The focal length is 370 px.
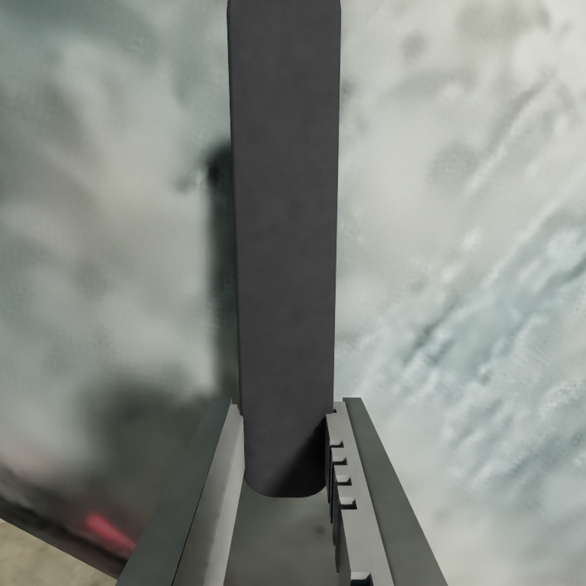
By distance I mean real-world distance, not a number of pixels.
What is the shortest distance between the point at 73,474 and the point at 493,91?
16.7cm

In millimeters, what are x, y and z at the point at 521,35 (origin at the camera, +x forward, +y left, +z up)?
(92, -57, 64)

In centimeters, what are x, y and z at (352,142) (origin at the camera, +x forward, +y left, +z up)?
(9.8, -1.6, 4.0)

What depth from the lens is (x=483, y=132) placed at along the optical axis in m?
0.097

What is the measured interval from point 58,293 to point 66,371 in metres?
0.024

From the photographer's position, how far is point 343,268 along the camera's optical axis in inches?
4.13

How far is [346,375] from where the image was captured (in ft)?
0.366

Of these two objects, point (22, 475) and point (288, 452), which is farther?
point (22, 475)

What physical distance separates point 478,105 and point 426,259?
4.1 cm

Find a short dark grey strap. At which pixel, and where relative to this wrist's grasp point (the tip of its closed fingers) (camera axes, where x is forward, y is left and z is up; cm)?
(271,33), offset (-1.8, 0.2, 6.5)

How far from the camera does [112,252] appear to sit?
10.4 cm

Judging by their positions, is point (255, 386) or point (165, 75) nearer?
point (255, 386)

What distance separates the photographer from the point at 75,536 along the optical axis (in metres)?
0.124

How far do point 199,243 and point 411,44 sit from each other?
75mm

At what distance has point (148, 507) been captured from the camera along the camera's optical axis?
0.400ft

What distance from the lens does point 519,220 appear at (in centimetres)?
10.2

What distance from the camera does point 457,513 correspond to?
0.122m

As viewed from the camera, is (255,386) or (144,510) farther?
(144,510)
